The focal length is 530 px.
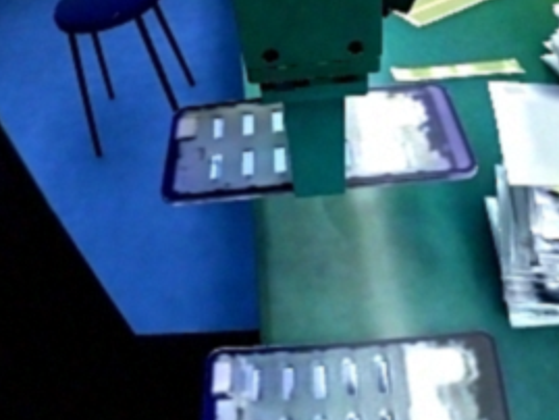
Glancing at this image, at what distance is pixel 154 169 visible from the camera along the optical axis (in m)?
1.473

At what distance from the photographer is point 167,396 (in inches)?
16.30

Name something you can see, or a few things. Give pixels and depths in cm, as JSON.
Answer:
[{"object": "stool", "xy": [104, 5], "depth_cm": 122.9}]

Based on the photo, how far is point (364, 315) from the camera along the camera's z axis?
0.991 feet

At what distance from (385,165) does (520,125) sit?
0.081 m

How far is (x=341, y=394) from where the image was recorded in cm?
26.9

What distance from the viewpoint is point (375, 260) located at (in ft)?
1.065

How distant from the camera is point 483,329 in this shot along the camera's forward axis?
0.945ft

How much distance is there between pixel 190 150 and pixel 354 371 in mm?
149

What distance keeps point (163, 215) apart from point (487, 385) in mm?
1179

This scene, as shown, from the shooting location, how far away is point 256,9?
0.148 metres

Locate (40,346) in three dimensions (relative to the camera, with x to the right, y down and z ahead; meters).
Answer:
(-0.107, 0.062, 0.218)

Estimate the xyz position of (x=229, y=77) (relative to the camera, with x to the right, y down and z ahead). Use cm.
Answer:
(-15.9, -43.2, 171.0)

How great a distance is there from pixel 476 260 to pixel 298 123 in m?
0.167

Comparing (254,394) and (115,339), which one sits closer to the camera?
(254,394)

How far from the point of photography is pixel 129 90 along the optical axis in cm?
172.8
